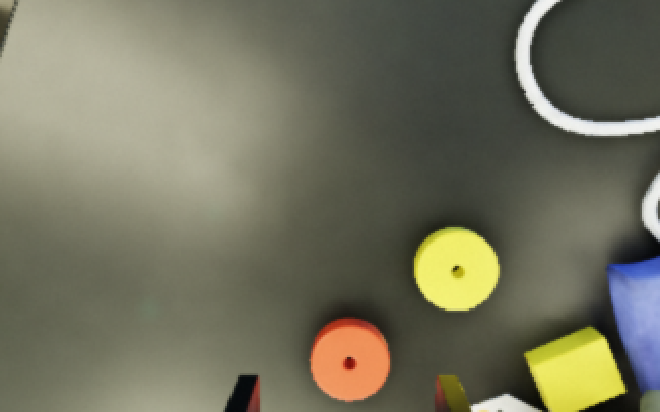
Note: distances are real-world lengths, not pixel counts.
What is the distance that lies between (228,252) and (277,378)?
61 millimetres

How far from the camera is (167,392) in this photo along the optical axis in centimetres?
26.3

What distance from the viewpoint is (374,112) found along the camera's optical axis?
0.246m

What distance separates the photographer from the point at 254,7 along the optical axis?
242 mm

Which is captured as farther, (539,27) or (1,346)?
(1,346)

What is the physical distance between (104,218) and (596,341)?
0.703ft

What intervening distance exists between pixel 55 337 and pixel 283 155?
0.131m

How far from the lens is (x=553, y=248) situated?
25.1cm

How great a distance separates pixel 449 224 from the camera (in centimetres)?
25.1

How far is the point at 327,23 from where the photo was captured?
9.54 inches

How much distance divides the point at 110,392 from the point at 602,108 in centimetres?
24.8

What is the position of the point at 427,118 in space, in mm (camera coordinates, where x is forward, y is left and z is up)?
(246, -41, 36)

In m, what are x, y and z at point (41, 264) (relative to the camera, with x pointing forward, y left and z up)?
(0.257, 0.127, -0.026)

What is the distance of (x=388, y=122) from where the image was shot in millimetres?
246

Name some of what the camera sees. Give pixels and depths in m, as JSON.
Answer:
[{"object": "orange disc", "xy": [366, 372], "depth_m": 0.247}, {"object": "small yellow block", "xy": [559, 372], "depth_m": 0.241}]

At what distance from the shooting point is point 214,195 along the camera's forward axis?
252mm
